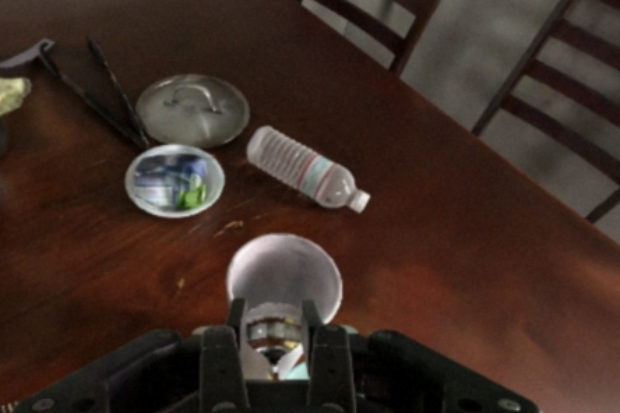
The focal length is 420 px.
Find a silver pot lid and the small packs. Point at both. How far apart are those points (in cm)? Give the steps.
Silver pot lid: at (194, 101), depth ≈ 72.5 cm
Small packs: at (158, 180), depth ≈ 54.3 cm
Offset in the image plane ≈ 16.5 cm
Depth offset = 72.5 − 54.3 = 18.2 cm
Distance = √(offset in the image plane² + depth offset²) = √(16.5² + 18.2²) = 24.6 cm
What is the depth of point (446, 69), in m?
1.392
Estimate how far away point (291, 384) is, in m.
0.121
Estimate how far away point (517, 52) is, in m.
1.193
